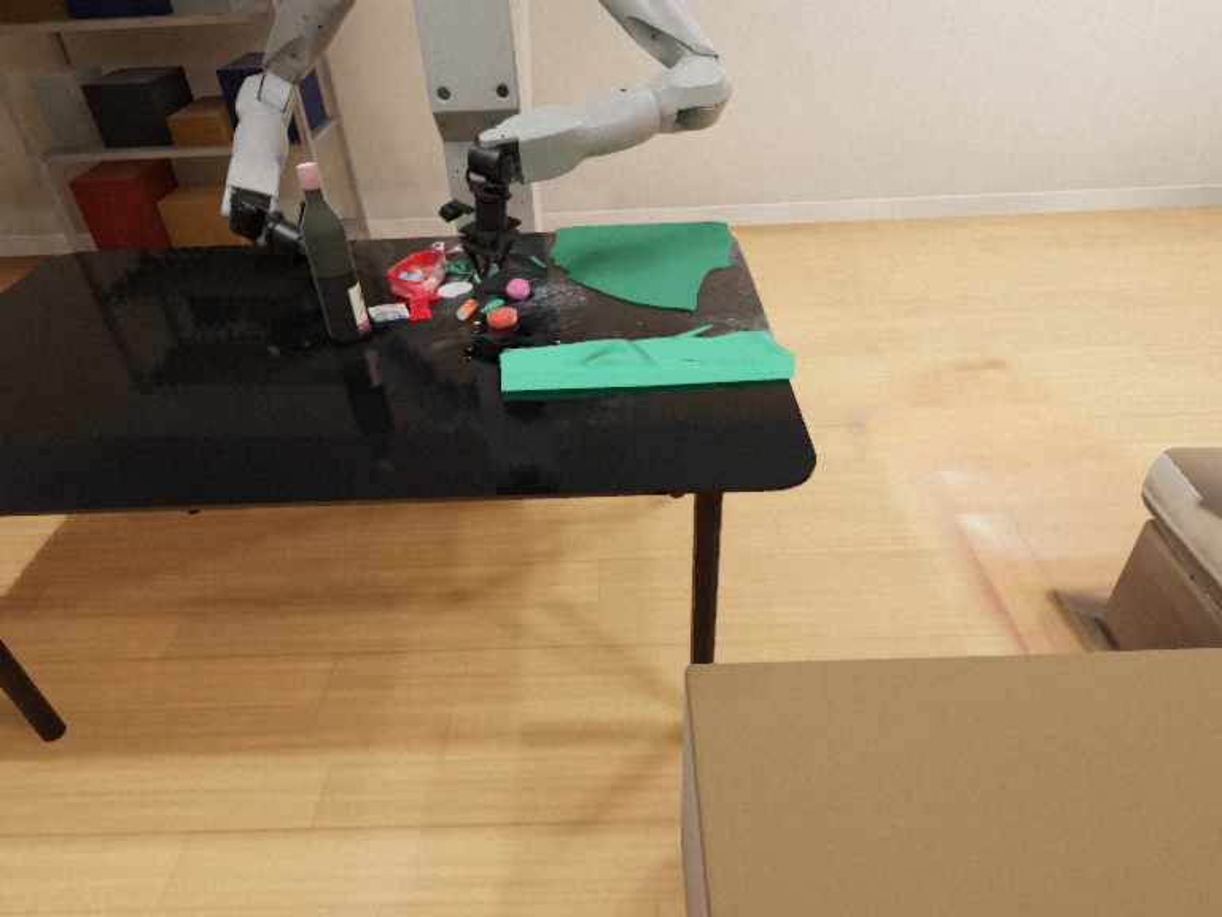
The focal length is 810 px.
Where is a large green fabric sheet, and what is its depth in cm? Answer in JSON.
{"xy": [638, 260], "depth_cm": 162.0}
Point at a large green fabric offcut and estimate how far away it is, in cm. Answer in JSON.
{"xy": [632, 360], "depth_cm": 130.4}
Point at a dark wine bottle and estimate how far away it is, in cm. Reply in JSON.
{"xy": [326, 266], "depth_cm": 132.1}
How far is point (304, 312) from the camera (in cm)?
151.3
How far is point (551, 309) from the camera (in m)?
1.48
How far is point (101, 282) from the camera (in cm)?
166.7
